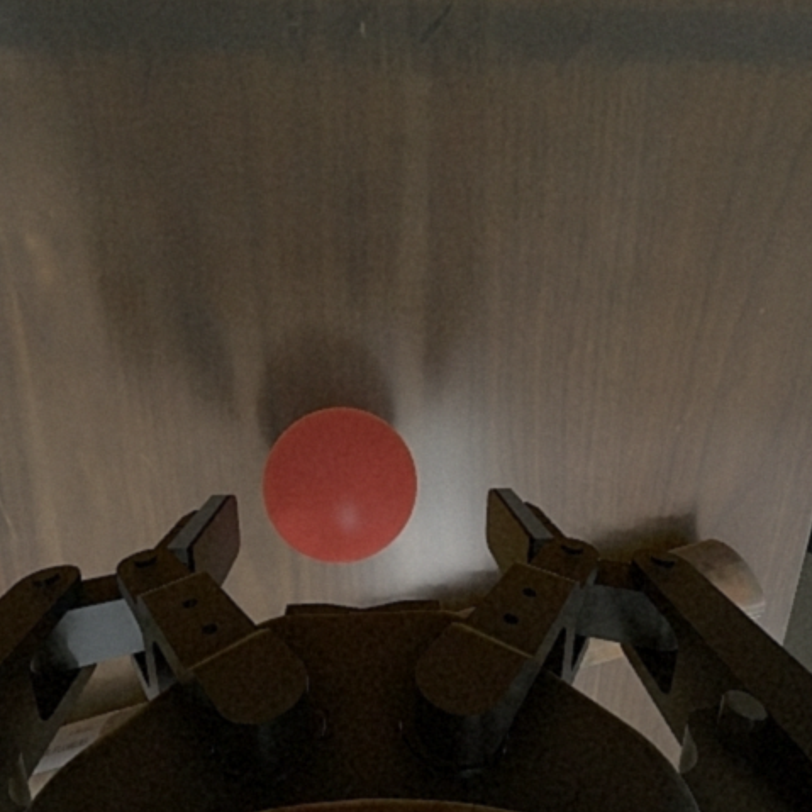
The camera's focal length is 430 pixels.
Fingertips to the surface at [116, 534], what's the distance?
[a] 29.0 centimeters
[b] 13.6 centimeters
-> [b]
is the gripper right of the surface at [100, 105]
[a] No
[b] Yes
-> [b]
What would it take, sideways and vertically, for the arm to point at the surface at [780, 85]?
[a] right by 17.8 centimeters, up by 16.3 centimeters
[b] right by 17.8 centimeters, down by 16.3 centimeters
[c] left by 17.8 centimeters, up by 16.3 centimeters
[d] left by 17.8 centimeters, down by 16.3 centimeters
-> [a]
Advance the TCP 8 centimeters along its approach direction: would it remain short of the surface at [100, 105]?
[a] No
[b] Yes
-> [a]
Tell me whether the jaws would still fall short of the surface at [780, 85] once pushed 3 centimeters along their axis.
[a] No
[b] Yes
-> [b]
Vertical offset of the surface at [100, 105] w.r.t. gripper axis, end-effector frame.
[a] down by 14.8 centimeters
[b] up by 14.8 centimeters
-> [b]
